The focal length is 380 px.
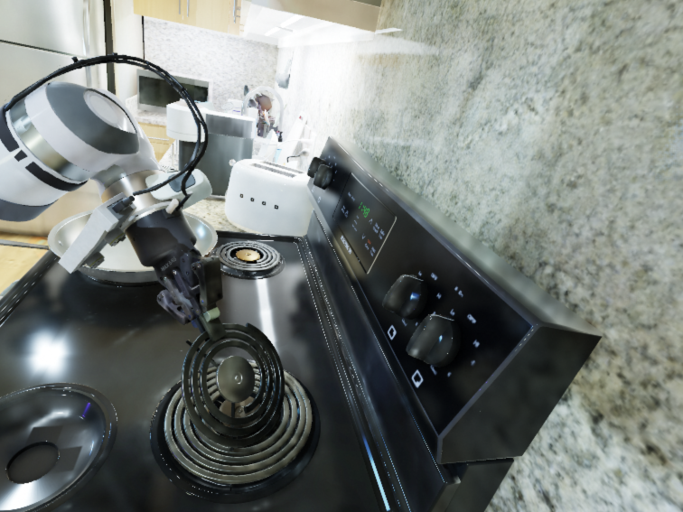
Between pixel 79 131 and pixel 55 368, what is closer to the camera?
pixel 79 131

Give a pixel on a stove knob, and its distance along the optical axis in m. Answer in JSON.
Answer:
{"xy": [404, 296], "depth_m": 0.428}

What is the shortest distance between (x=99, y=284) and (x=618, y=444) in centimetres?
77.8

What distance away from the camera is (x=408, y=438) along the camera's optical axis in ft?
1.472

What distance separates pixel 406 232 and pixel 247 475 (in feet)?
1.125

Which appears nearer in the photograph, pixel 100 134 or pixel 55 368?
pixel 100 134

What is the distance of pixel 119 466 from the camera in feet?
1.359

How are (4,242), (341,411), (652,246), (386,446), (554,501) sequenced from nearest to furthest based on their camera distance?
(652,246) → (554,501) → (386,446) → (341,411) → (4,242)

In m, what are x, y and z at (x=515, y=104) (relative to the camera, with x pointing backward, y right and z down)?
(-0.430, 0.191, -0.169)

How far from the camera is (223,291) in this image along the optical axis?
0.755 m

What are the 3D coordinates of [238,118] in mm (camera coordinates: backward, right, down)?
(-1229, -345, -458)

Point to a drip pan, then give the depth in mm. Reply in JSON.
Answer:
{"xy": [23, 474], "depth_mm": 415}

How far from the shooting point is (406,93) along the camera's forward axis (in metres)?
0.690

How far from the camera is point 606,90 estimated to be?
330 millimetres

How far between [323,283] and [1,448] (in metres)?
0.563

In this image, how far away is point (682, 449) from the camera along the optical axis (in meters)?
0.269

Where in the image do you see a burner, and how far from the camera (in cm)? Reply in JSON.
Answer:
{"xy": [236, 381], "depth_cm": 47.2}

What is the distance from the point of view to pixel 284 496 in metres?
0.428

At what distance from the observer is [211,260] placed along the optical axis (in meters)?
0.448

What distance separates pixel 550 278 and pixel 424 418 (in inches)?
7.15
